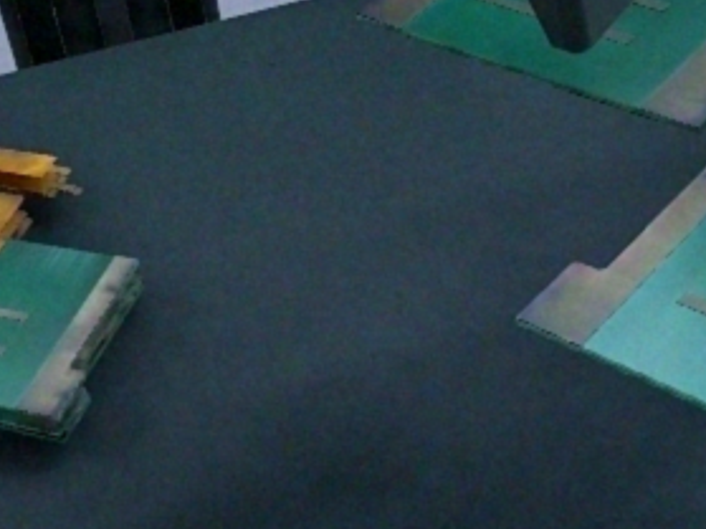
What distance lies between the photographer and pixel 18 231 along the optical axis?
30.2 centimetres

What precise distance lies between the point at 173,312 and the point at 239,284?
0.53 inches

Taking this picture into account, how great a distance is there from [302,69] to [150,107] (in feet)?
0.112

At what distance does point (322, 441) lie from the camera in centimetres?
25.9

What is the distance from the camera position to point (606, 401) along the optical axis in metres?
0.259

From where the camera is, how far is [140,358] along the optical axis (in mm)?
278

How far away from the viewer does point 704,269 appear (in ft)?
0.539

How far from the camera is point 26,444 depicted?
0.872 ft

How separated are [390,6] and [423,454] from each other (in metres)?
0.078

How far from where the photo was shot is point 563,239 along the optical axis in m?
0.290

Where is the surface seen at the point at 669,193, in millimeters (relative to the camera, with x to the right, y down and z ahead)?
(59, -13, 296)

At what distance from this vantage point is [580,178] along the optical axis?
0.302 metres

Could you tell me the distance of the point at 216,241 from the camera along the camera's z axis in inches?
11.80

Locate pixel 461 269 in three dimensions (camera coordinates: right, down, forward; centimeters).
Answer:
(2.0, 0.1, 28.6)

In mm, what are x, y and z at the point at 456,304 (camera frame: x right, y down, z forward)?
(18, 7, 280)
